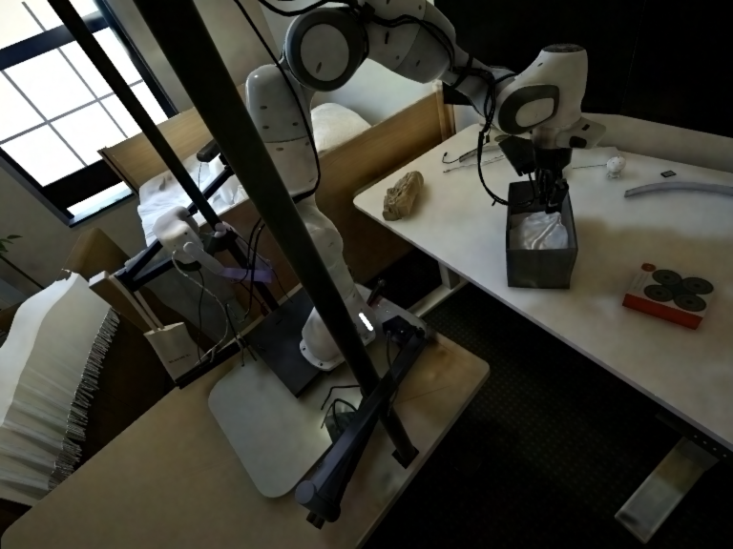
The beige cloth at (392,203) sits 118.6 cm from the camera.
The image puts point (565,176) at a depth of 112.7 cm.
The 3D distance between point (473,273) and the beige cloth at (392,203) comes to 39.9 cm.
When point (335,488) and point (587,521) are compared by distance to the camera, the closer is point (335,488).
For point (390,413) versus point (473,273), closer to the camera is point (390,413).
